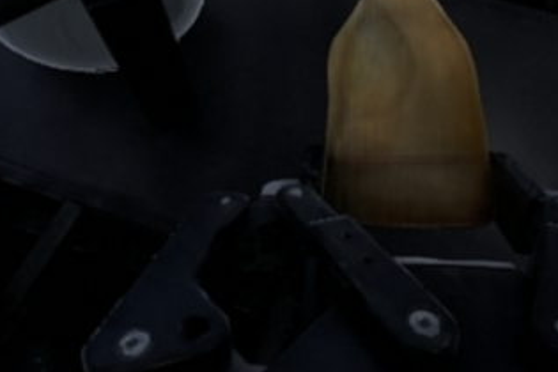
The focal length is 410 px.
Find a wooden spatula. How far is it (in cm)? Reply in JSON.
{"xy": [426, 69], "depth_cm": 16.6}
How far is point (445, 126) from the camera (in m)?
0.16
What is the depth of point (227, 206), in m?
0.11
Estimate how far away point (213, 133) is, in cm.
23.1
